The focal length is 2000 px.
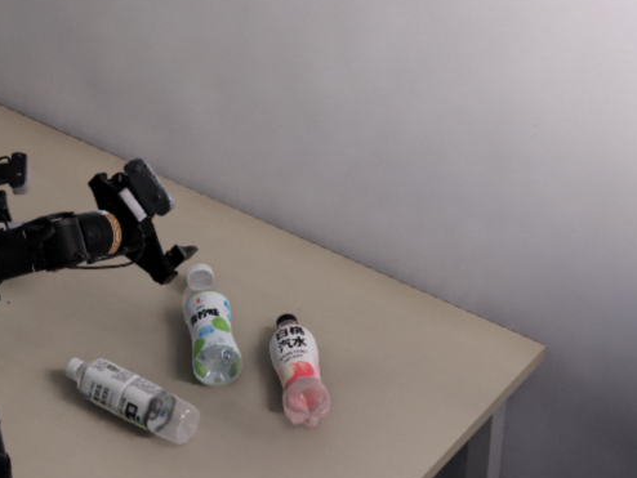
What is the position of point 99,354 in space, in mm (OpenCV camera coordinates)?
(-317, 169, 2916)

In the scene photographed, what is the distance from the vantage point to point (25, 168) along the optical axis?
2846 millimetres

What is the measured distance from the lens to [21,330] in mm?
2958

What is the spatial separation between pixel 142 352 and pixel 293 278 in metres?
0.28

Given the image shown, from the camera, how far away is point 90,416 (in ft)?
9.22

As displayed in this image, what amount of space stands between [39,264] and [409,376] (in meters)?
0.73

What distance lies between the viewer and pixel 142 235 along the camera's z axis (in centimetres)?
242.7

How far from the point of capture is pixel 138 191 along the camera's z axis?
7.964 ft

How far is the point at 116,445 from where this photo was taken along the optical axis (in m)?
2.77

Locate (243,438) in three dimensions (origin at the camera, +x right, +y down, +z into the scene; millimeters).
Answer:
(-105, 277, 2780)

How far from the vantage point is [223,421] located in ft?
9.21

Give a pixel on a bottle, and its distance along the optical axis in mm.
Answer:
(213,302), 2913 mm

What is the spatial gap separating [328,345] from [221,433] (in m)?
0.24

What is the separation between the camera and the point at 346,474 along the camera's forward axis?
2.73 m

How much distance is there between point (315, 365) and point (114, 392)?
28.5 centimetres
